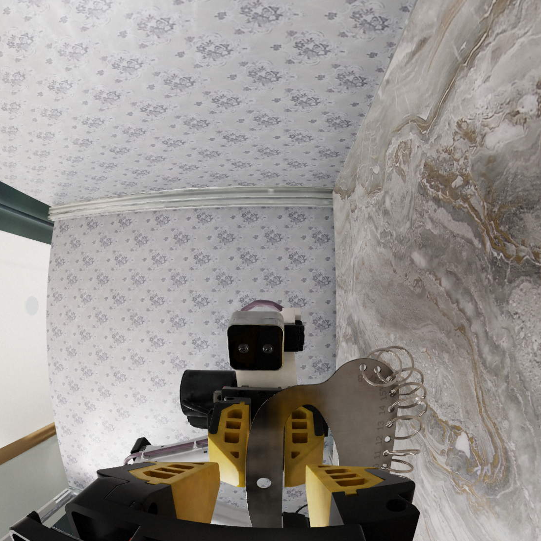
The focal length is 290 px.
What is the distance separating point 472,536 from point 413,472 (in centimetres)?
11.7

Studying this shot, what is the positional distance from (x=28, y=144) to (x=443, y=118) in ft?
2.378

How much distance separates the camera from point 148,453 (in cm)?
33.2

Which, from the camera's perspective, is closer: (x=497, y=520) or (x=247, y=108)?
(x=497, y=520)

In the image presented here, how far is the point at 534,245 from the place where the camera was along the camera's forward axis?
0.112 m

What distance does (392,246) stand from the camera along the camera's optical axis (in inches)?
13.25

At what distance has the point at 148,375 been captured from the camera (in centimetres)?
74.3

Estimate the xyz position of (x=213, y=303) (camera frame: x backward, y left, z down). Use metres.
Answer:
(-0.765, 0.153, 0.088)

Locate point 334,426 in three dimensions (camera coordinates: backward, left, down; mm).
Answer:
(-138, -34, 84)

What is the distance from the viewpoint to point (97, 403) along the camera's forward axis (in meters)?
0.735

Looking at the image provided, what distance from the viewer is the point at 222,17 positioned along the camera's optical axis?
0.831 ft

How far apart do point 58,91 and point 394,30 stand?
1.640 ft

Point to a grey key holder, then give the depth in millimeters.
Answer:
(354, 389), 142 millimeters

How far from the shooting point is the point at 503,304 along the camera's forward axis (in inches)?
5.47

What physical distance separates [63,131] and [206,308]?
0.556m

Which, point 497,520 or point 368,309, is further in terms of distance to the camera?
point 368,309

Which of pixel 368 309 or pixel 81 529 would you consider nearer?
pixel 81 529

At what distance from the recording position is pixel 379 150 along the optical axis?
0.363m
